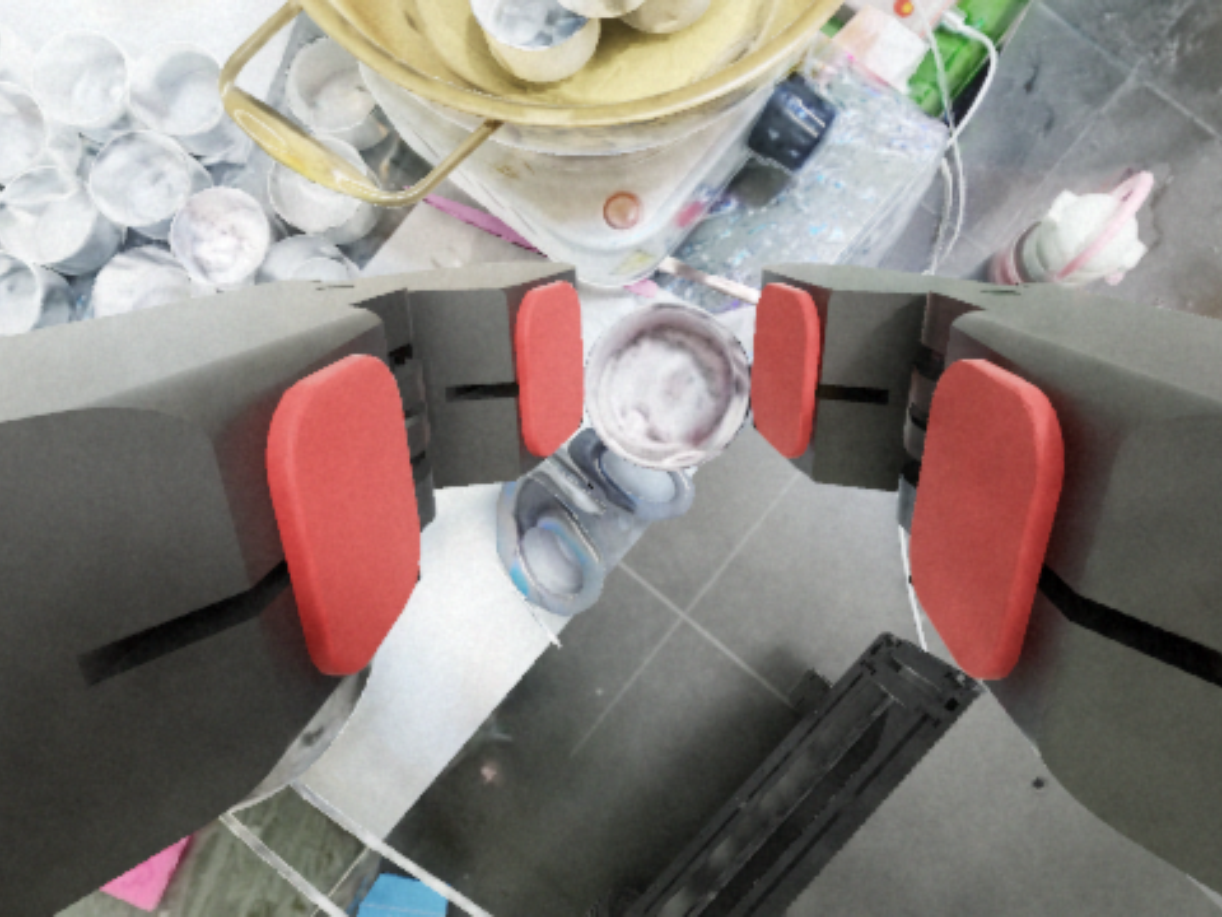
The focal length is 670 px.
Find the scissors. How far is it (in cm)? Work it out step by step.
Position in the image: (530, 492)
Opposite edges: (547, 610), (552, 466)
Size in the image = sqrt((552 - 547)**2 + (610 - 466)**2) = 144 px
Physical size ~ 6.1 cm
Distance = focal length * physical size / size in the image = 670 * 6.1 / 144 = 28.4 cm
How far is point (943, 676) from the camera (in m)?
0.447
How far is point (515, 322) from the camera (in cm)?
12.4
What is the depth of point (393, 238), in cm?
29.6
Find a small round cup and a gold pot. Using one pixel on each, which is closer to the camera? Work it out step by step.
Small round cup: pixel (655, 390), depth ~ 18.0 cm
Gold pot: pixel (683, 70), depth ~ 23.5 cm
Depths: 18.0 < 23.5
Answer: small round cup
